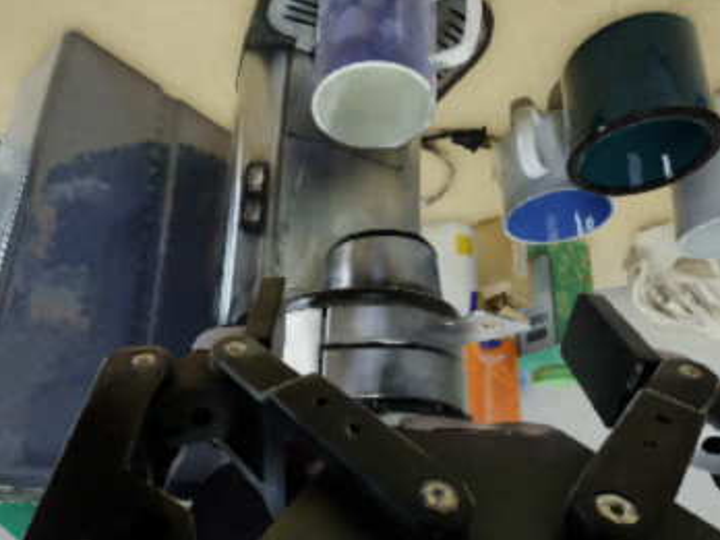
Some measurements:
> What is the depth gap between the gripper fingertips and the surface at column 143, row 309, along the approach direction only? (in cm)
20.5 centimeters
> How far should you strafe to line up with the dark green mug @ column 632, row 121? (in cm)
17.2 centimeters to the right
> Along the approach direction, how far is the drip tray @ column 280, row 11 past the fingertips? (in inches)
11.2 inches
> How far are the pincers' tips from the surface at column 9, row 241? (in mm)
303 millimeters
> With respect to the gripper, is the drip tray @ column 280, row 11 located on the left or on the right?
left
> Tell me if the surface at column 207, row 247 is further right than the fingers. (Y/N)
N
